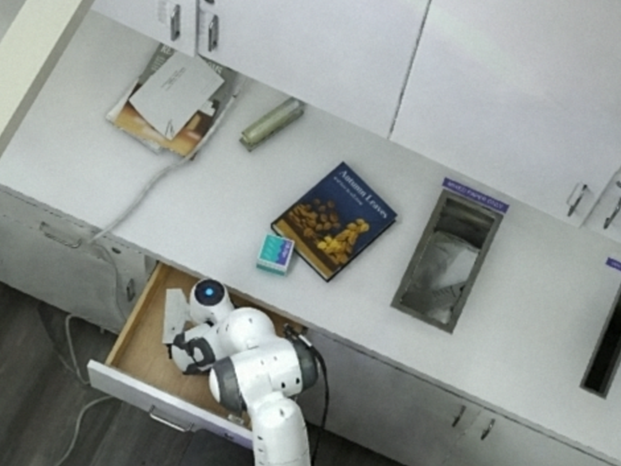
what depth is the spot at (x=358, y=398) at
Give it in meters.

3.69m

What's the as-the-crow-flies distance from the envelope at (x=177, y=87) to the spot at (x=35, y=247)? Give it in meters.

0.59m

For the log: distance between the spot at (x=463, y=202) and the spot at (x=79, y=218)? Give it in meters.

0.93m

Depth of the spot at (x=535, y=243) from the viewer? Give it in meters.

3.49m

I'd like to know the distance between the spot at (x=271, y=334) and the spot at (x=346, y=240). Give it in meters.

0.60m

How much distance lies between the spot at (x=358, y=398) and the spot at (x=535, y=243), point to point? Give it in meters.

0.62m

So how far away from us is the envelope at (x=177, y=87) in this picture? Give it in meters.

3.55m

